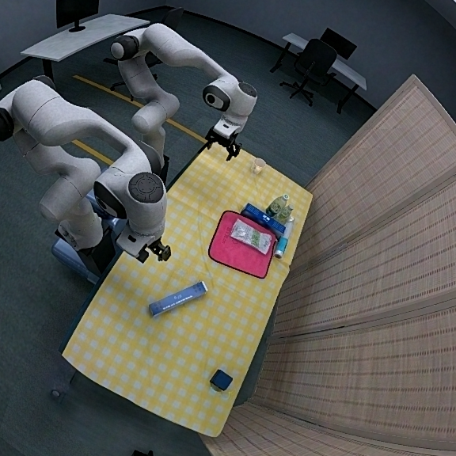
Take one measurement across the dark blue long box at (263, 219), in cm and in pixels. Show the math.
Physical span ≈ 24.2 cm
Edges: (243, 207), (283, 232)
Apparent span = √((283 - 243)² + (232 - 207)²) = 47 px
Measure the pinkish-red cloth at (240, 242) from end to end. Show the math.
Physical span ≈ 31.0 cm
Edges: (214, 232), (273, 255)
Apparent span = √((273 - 214)² + (255 - 232)²) = 63 px
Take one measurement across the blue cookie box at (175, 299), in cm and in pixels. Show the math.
Physical span ≈ 24.4 cm
Edges: (151, 311), (205, 285)
Apparent span = √((205 - 151)² + (311 - 285)²) = 60 px
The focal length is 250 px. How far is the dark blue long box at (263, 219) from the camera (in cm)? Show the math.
Depth = focal length · physical span / apparent span = 250 · 24.2 / 47 = 128.7 cm
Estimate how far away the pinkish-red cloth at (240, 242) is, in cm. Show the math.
Depth = focal length · physical span / apparent span = 250 · 31.0 / 63 = 123.0 cm
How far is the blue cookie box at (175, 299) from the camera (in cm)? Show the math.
Depth = focal length · physical span / apparent span = 250 · 24.4 / 60 = 101.7 cm
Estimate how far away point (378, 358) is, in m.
0.816
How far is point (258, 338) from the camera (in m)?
1.076
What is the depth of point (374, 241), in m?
1.086
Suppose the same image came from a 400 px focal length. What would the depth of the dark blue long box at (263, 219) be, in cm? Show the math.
Depth = focal length · physical span / apparent span = 400 · 24.2 / 47 = 206.0 cm
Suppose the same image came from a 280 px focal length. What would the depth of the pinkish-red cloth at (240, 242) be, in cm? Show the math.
Depth = focal length · physical span / apparent span = 280 · 31.0 / 63 = 137.8 cm
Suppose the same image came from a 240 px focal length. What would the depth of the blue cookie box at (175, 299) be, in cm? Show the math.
Depth = focal length · physical span / apparent span = 240 · 24.4 / 60 = 97.6 cm
